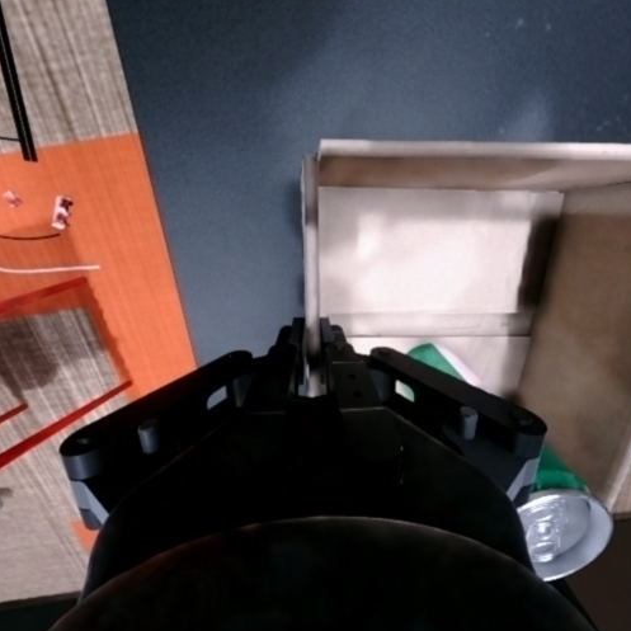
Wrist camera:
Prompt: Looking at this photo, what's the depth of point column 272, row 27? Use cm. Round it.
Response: about 15 cm

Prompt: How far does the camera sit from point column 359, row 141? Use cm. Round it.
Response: about 9 cm

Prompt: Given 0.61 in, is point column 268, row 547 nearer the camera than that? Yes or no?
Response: no

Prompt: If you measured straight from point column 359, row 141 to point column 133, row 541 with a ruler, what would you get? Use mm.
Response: about 121 mm

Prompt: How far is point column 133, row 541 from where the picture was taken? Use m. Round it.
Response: about 0.05 m

